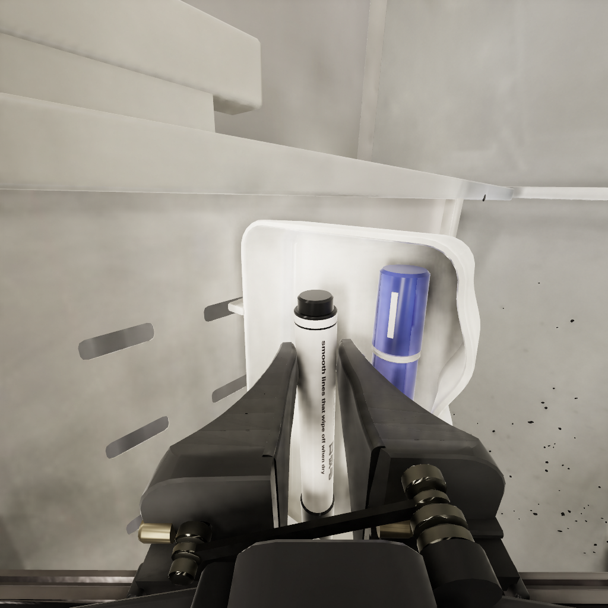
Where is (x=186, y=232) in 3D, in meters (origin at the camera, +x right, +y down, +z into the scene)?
(-0.041, -0.025, 0.103)

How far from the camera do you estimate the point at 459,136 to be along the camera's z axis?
593 mm

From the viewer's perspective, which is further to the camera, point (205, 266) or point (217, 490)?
point (205, 266)

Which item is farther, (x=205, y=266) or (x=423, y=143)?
(x=423, y=143)

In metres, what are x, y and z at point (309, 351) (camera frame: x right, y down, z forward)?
(0.002, 0.018, 0.111)

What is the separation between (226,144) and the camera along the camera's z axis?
9.5 cm

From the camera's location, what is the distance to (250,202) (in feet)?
0.394

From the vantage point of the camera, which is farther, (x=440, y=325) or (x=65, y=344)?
(x=440, y=325)

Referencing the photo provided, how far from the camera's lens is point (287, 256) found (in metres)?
0.137

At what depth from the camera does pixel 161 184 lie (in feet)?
0.274

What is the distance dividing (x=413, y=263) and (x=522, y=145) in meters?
0.615

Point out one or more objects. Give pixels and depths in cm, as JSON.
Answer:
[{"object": "white marker", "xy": [307, 320], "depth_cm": 10.7}]

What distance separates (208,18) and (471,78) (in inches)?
26.73

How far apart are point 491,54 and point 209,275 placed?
2.325 feet

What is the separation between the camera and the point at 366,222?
0.620 ft

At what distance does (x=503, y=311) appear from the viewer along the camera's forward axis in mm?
616

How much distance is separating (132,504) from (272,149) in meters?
0.145

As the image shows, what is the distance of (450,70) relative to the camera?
57.7 cm
